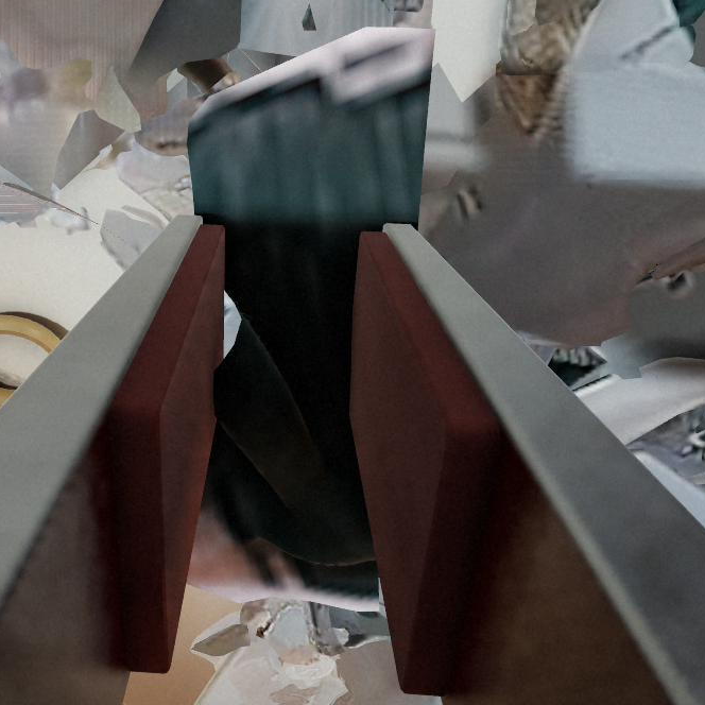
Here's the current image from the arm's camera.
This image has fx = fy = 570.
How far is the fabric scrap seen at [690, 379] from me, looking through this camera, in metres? 0.243 m
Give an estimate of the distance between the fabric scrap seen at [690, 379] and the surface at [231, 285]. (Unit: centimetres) 21.8 cm
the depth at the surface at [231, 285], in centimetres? 7.4 cm
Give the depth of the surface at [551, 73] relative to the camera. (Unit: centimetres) 22.2 cm
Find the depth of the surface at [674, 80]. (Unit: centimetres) 21.2 cm
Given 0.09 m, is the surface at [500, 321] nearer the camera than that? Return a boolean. True
